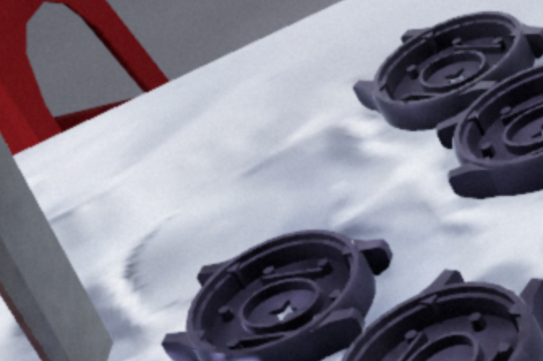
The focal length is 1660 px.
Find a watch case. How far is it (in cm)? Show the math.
Position in the image: (266, 282)
Endpoints: (167, 354), (390, 262)
Size in pixels = sqrt((390 - 167)**2 + (354 - 262)**2) = 241 px
Physical size ~ 6.0 cm
Distance from the camera = focal length * physical size / size in pixels = 1660 * 6.0 / 241 = 41.3 cm
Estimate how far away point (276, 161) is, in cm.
48.7
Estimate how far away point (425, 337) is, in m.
0.381
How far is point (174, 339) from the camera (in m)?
0.410
